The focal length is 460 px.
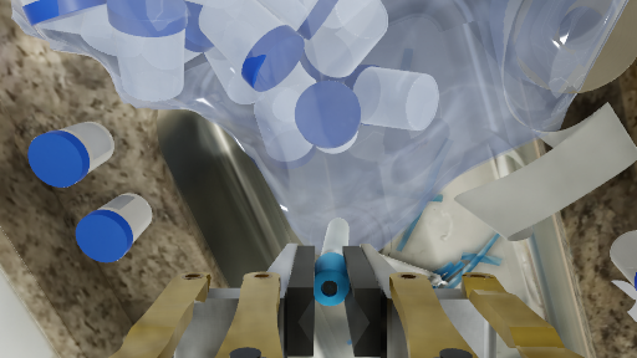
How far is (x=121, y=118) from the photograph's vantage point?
412mm

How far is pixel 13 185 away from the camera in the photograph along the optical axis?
40.0 centimetres

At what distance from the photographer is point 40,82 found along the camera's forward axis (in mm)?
408

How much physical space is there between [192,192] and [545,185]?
1.086 ft

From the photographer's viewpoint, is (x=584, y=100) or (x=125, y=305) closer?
(x=584, y=100)

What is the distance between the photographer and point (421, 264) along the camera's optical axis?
0.618 meters

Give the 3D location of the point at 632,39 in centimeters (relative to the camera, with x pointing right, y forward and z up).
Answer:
(20.7, 30.5, 9.2)

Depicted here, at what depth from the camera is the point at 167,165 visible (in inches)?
17.35

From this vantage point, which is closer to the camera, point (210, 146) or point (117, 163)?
point (117, 163)

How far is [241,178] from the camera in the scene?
0.589 meters

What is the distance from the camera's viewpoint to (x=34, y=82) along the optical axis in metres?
0.408

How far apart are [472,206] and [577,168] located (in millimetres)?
85

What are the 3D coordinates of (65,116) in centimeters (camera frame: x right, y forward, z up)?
(-22.7, 41.6, 5.6)

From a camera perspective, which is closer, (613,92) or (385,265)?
(385,265)

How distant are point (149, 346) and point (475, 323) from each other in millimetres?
80

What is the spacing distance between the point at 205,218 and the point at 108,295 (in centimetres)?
12.2

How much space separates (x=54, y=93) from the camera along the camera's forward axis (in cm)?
41.0
